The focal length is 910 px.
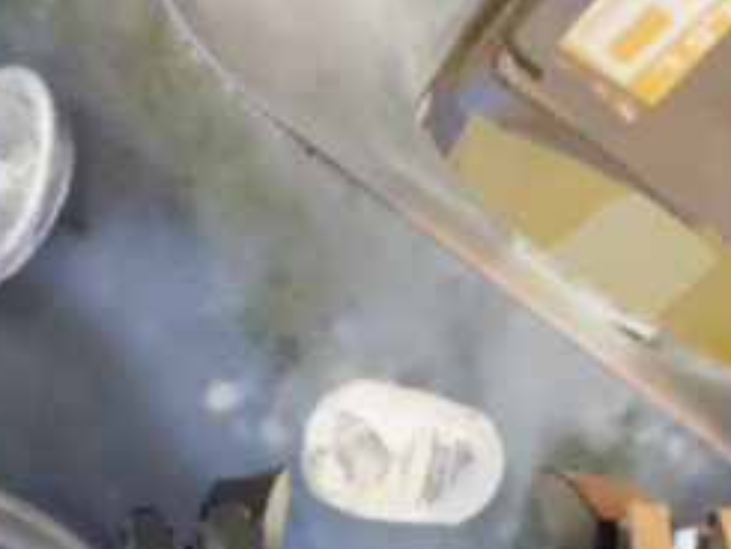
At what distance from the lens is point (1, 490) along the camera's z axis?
0.847ft

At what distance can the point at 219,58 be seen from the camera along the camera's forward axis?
0.297 m

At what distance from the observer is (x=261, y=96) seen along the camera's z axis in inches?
12.10

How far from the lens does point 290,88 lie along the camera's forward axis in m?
0.343

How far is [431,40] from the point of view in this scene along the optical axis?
17.96 inches

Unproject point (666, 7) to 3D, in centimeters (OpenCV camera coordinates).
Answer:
(11.0, -9.7, 34.4)

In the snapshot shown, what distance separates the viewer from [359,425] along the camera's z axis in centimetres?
23.2

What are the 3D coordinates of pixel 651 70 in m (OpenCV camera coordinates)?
(0.111, -0.079, 0.363)

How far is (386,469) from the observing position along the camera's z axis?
9.15 inches

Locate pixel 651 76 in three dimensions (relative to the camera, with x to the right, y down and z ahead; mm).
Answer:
(111, -77, 364)

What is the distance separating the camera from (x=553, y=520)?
206mm

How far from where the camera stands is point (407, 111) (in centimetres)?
44.9
